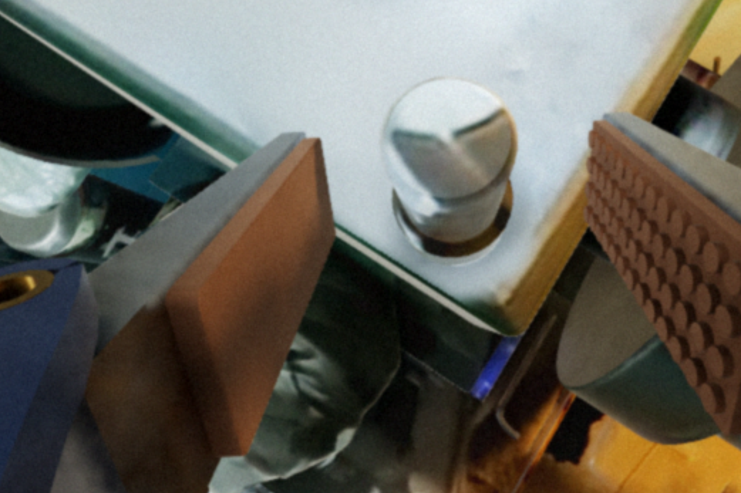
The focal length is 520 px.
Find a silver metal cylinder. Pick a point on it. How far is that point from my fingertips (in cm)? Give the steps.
Where the fingertips would meet: pixel (455, 176), depth ≈ 9.9 cm
Silver metal cylinder: pixel (437, 127), depth ≈ 8.1 cm
Ahead = object depth − fingertip depth = 8.1 − 9.9 = -1.8 cm
Right of the fingertips ≈ -0.3 cm
Down from the fingertips ≈ -0.6 cm
Straight-line distance = √(ahead² + right² + down²) = √((-1.8)² + (-0.3)² + (-0.6)²) = 1.9 cm
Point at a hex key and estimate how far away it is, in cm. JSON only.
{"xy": [498, 414], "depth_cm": 38.8}
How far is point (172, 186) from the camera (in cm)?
39.0
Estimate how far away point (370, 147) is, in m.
0.146
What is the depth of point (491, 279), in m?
0.138
